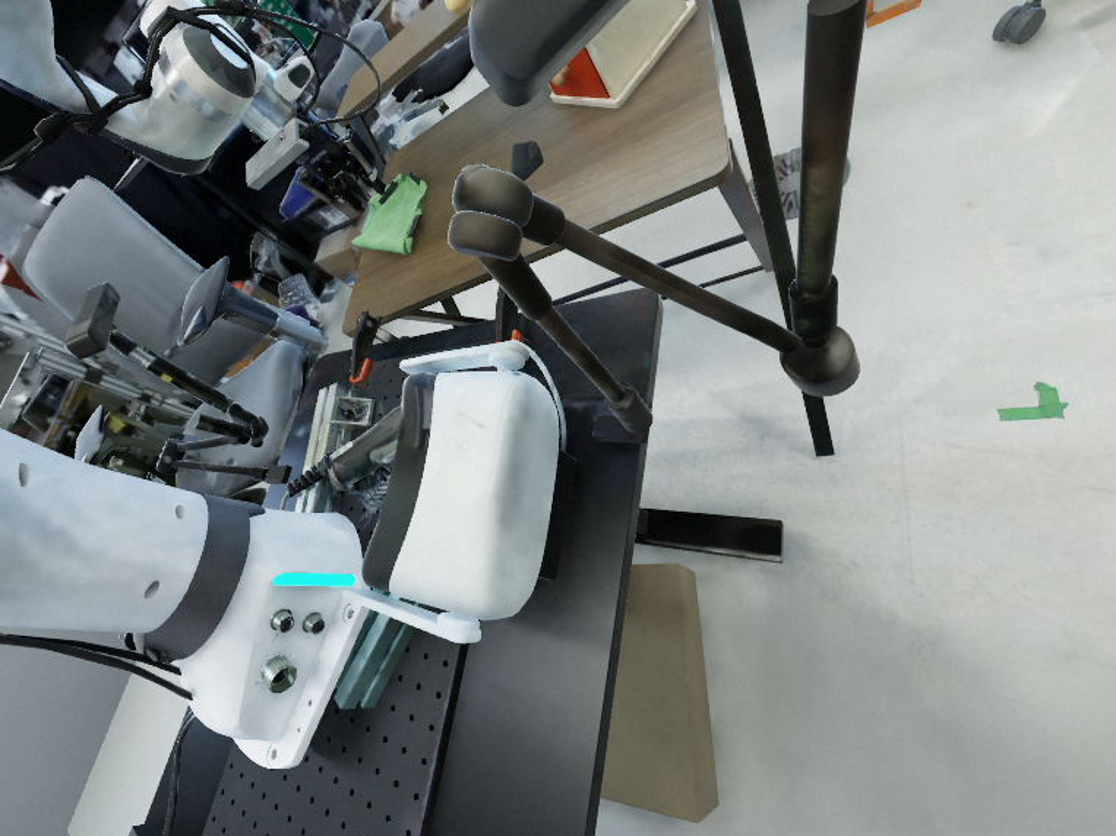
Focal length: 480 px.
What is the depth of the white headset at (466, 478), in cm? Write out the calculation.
True span ≈ 19.3 cm
Endpoints: (428, 631), (501, 342)
Apparent span = √((501 - 428)² + (631 - 342)²) = 298 px
Depth = focal length · true span / apparent span = 480 · 19.3 / 298 = 31.1 cm
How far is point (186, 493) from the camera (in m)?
0.386
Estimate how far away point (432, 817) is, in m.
0.389
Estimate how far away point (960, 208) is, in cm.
96.7
